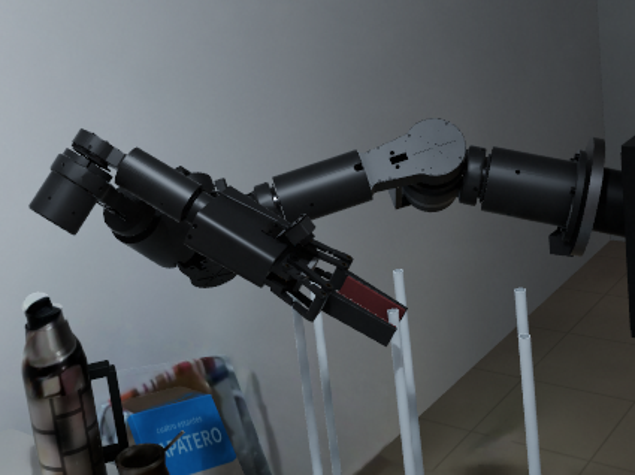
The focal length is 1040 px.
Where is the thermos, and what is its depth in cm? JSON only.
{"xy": [63, 448], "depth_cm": 159.0}
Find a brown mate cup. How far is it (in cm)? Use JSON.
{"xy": [129, 463], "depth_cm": 162.0}
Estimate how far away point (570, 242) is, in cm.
143.0
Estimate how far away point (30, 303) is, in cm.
158.0
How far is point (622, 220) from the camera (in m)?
1.392
